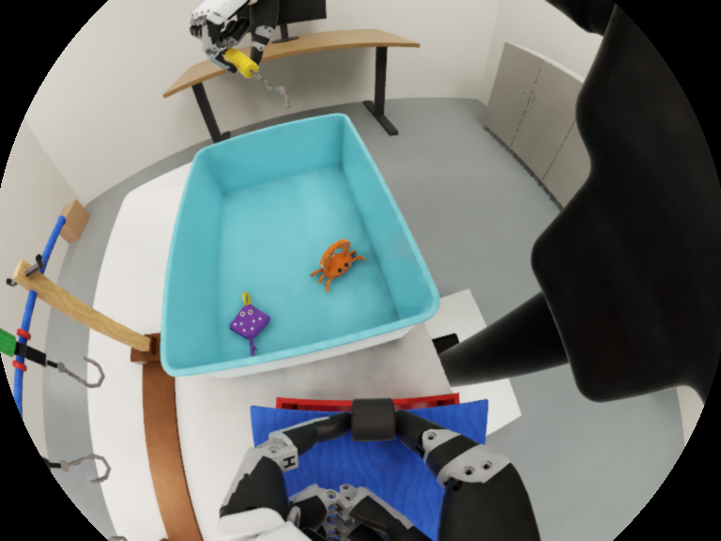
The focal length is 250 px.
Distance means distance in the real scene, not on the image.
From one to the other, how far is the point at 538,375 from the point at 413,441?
117.2 centimetres

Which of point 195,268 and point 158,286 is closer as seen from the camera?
point 195,268

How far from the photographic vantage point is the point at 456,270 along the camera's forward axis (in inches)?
44.93

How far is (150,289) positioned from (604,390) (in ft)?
1.90

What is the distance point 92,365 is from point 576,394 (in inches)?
64.44

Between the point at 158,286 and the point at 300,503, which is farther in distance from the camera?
the point at 158,286

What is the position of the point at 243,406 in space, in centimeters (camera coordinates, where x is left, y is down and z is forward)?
(12.5, 14.5, 22.5)

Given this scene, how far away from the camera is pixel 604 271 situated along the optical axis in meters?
0.15

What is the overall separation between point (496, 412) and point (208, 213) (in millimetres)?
1007

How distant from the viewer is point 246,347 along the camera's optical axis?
0.835 ft

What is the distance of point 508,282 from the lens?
43.55 inches

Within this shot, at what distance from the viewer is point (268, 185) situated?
14.90 inches

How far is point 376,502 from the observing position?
0.227 feet

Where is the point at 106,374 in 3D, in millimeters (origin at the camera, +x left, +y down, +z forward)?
(380, 155, 221)

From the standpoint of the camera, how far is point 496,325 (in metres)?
0.42

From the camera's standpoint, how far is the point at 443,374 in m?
0.24
